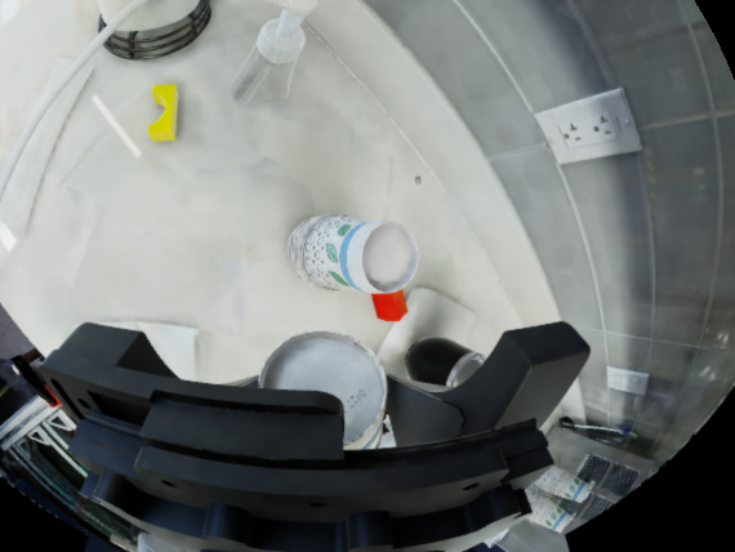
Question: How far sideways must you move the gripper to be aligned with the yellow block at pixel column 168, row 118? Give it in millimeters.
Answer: left by 177 millimeters

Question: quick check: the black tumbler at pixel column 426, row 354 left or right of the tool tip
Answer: right

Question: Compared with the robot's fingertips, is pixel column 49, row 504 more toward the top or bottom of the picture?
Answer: bottom

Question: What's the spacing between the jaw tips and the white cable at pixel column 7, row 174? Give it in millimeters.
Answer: 370 millimeters

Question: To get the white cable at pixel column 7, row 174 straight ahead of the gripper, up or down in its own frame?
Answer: up

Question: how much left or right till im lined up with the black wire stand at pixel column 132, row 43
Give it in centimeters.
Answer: left by 24.2 centimeters

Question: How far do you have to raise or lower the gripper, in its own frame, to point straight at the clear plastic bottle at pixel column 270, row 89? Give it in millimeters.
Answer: up by 163 millimeters

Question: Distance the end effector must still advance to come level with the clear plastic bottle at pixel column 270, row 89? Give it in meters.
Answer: 0.246 meters

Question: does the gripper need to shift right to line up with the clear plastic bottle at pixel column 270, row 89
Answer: no

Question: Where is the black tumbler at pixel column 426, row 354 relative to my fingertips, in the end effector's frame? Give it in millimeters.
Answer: right by 142 millimeters, down by 173 millimeters, forward by 184 millimeters

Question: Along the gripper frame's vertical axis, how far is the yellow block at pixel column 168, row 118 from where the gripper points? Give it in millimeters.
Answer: up by 140 millimeters

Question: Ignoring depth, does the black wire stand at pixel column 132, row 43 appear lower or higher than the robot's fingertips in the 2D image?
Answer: higher

